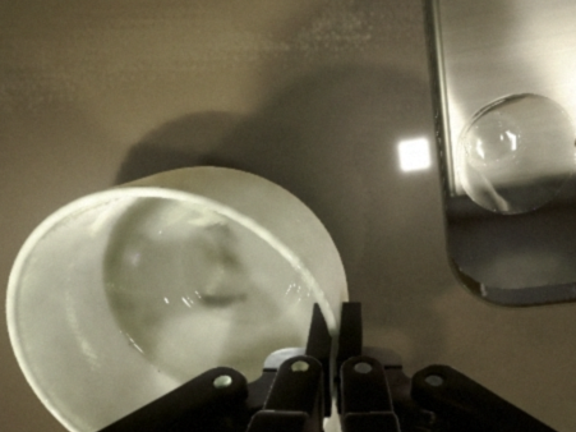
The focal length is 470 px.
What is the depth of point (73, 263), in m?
0.17
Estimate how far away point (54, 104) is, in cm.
20.3
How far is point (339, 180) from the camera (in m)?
0.21
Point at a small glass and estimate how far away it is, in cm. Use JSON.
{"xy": [507, 171], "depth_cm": 35.8}
